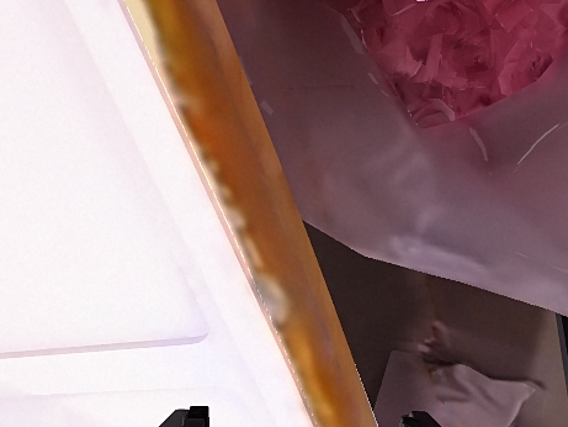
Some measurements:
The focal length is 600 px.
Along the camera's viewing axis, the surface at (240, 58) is 0.36 m out.
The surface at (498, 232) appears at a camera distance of 0.34 m.
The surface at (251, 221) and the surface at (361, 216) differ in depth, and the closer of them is the surface at (251, 221).
